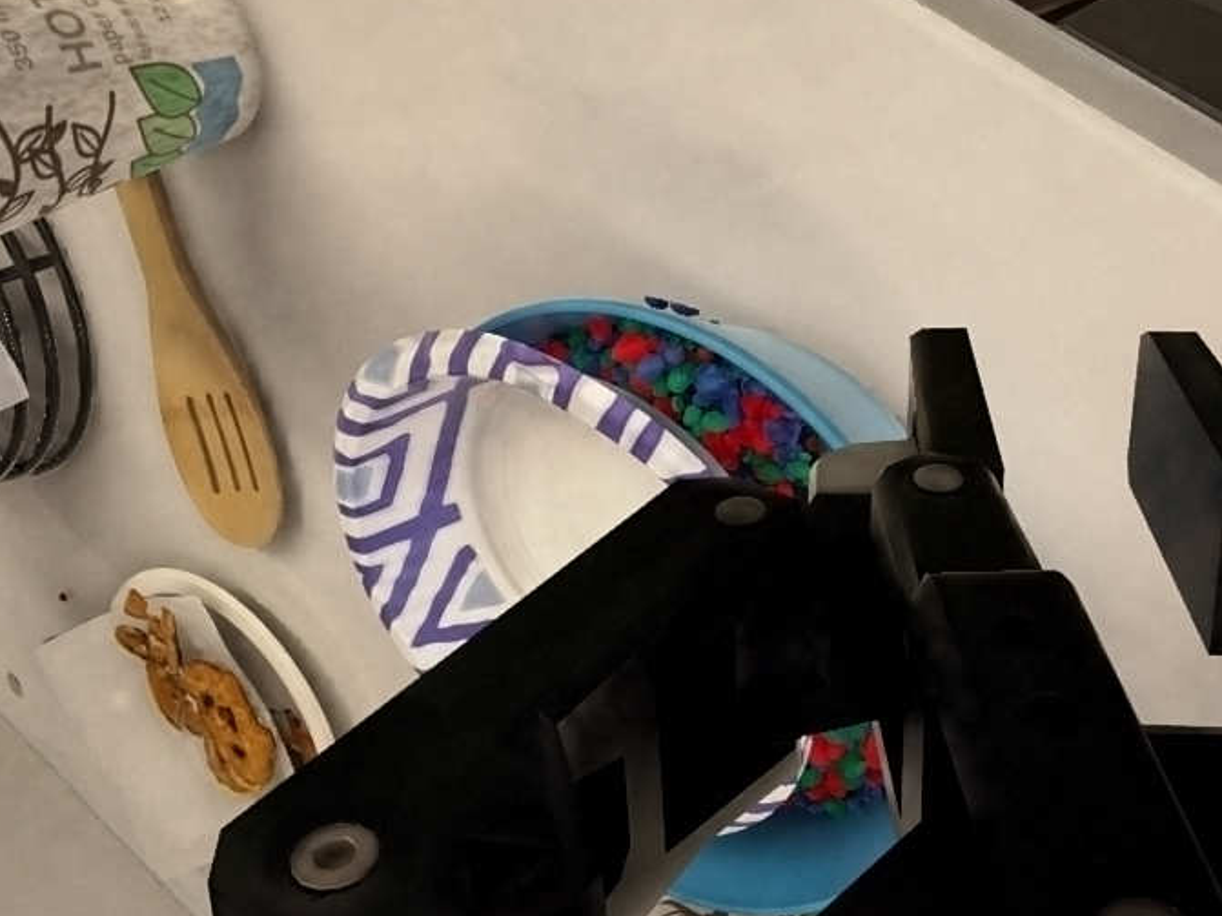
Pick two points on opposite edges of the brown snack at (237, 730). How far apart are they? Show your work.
Actual size: about 6.0 cm
Opposite edges: (202, 659), (265, 786)
Apparent size = sqrt((265 - 202)^2 + (786 - 659)^2) = 142 px
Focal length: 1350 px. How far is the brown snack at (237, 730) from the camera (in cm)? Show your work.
Distance from the camera = focal length * actual size / apparent size = 1350 * 6.0 / 142 = 57.0 cm
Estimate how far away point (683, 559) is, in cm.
11.2
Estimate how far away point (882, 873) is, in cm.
8.4
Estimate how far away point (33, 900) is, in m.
0.66
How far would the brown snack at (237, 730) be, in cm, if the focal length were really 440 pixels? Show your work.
Distance from the camera = focal length * actual size / apparent size = 440 * 6.0 / 142 = 18.6 cm
